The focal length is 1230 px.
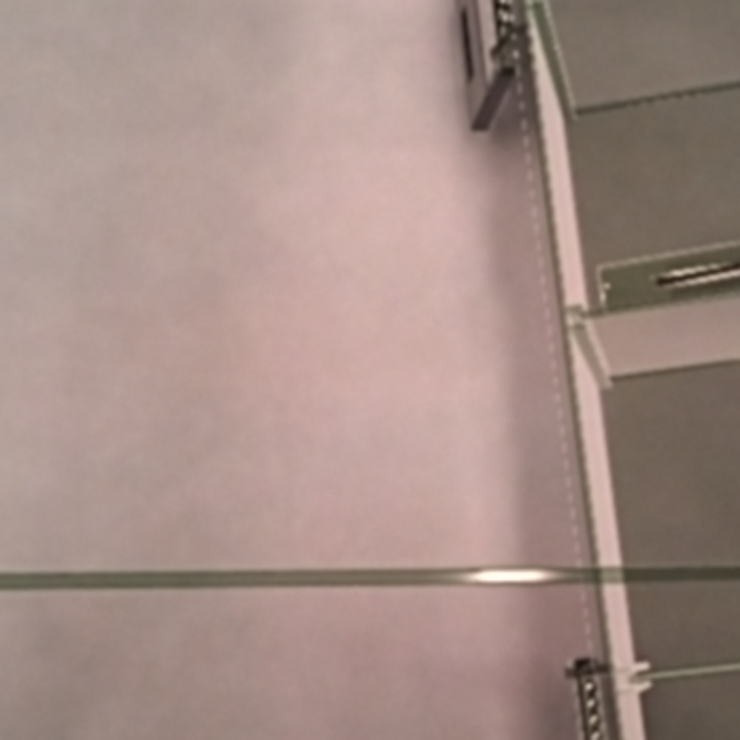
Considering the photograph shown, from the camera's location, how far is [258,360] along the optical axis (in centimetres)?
21.4

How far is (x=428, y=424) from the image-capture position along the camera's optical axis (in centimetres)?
20.4

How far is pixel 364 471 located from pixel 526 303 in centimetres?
3.9

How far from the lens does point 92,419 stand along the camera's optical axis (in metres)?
0.219

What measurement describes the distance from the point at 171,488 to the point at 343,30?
87 mm

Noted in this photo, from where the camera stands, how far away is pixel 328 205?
21.7cm

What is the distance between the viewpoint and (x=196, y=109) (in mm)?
228

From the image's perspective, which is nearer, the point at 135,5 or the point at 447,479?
the point at 447,479

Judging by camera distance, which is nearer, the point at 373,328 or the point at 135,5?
the point at 373,328

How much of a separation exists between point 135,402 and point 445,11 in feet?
0.288

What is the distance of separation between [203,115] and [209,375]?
0.048 meters

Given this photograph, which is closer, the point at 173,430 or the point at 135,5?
the point at 173,430

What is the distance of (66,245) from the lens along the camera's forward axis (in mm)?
227

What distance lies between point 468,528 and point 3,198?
0.346ft

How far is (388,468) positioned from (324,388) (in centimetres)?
1.8

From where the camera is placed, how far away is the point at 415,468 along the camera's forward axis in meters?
0.203

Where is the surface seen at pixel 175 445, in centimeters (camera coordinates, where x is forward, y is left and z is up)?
(21.4, 3.3, -1.3)

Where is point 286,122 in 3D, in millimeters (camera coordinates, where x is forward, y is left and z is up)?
(223, 15, 44)

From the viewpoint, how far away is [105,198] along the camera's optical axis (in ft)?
0.747

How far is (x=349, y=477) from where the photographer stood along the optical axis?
20.5cm

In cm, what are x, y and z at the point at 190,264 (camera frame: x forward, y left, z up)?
(22.1, 3.1, 1.8)
